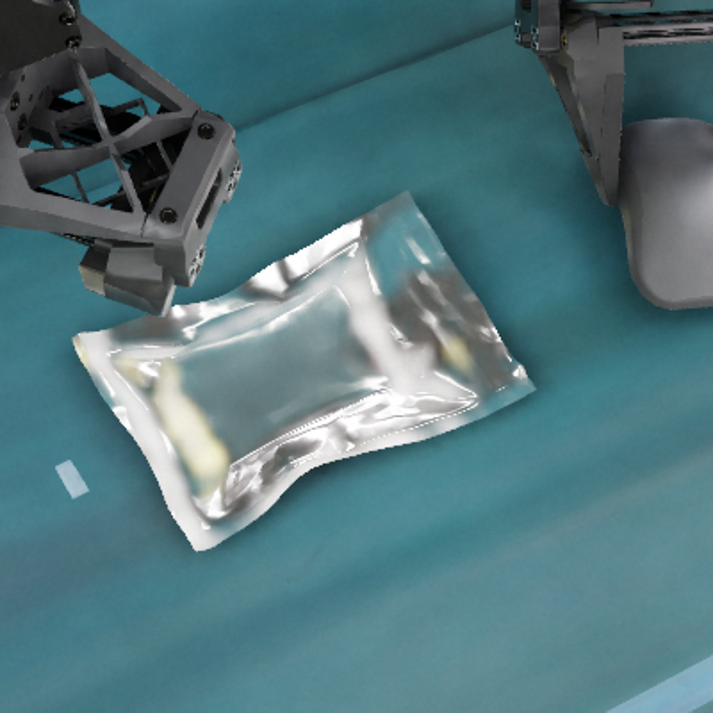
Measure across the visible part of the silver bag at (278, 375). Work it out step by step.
Actual span ≈ 17.1 cm
Edge pixels: (137, 443), (468, 285)
Apparent span = sqrt((468 - 137)^2 + (443 - 285)^2) = 367 px
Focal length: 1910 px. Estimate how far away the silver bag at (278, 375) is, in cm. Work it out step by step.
Distance = focal length * actual span / apparent span = 1910 * 17.1 / 367 = 89.0 cm
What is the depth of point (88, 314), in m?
0.882
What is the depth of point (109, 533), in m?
0.829
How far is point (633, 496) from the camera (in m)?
0.861
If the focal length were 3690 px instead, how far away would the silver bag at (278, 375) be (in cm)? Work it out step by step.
Distance = focal length * actual span / apparent span = 3690 * 17.1 / 367 = 171.9 cm
